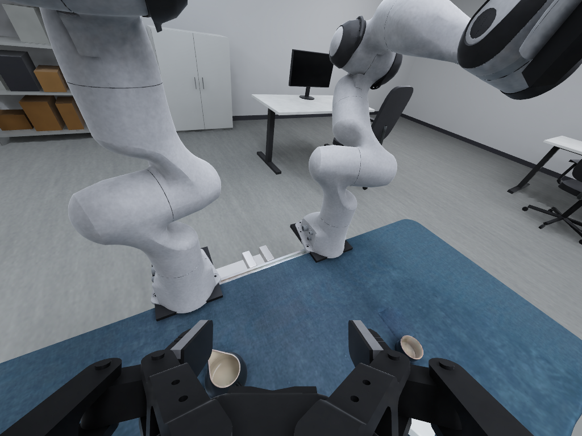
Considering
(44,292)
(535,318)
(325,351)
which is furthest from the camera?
(44,292)

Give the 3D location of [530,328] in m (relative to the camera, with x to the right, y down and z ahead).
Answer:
(0.758, 0.350, 0.692)

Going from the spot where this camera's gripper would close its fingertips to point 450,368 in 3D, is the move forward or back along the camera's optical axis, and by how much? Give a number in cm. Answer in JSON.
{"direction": "back", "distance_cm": 5.9}

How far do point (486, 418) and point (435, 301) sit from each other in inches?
32.01

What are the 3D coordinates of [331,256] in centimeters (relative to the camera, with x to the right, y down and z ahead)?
(14.6, 14.0, 79.6)

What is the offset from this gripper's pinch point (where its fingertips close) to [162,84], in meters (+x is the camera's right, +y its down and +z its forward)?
(-0.182, -0.269, 0.177)

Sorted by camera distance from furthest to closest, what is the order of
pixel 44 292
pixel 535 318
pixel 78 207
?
pixel 44 292, pixel 535 318, pixel 78 207

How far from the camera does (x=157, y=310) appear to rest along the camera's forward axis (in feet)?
1.902

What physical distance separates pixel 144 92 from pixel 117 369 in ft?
1.080

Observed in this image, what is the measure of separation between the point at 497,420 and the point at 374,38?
2.354 feet

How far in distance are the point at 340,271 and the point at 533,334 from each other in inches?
23.99

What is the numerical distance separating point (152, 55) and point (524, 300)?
1.231 meters

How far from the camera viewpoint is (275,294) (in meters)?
0.670

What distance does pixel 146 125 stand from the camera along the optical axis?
1.012ft

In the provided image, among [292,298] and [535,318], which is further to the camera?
[535,318]

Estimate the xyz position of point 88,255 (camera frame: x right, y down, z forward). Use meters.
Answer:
(-1.412, 0.260, 1.527)

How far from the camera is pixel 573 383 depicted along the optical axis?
22.94 inches

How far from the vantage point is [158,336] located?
543 mm

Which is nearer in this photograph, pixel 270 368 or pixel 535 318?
pixel 270 368

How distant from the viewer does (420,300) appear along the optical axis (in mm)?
720

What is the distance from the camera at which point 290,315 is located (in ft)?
2.054

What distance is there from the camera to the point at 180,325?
0.569m

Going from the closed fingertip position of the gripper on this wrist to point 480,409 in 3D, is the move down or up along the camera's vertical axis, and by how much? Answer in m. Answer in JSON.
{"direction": "up", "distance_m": 0.016}

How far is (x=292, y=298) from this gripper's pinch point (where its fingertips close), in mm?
551

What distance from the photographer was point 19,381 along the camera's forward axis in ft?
1.474

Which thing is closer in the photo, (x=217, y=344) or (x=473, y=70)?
(x=473, y=70)

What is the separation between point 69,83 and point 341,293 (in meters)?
0.737
